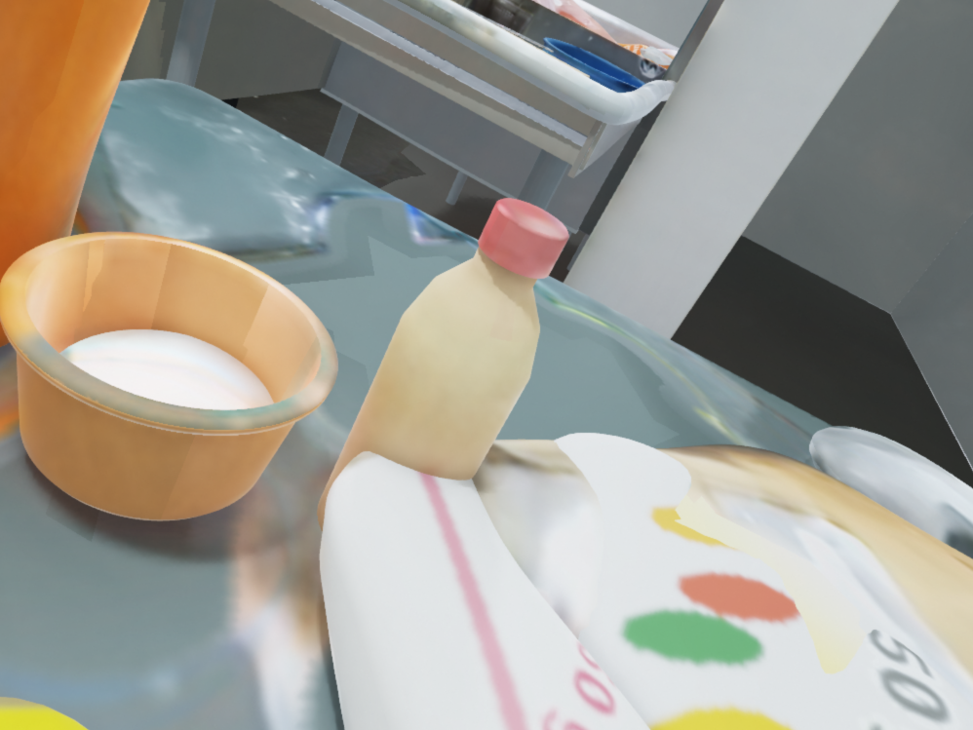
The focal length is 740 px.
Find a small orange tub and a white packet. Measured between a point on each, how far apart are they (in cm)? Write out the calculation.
Small orange tub: at (192, 365), depth ≈ 33.0 cm
White packet: at (434, 642), depth ≈ 22.1 cm
Difference across the image ≈ 13.2 cm
Depth difference = 33.0 - 22.1 = 10.9 cm
Total distance = √(difference across the image² + depth difference²) = √(13.2² + 10.9²) = 17.1 cm
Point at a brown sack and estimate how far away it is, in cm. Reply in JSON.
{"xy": [842, 560], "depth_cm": 33.9}
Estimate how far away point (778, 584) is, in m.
0.301
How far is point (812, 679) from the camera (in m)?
0.262
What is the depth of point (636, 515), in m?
0.308
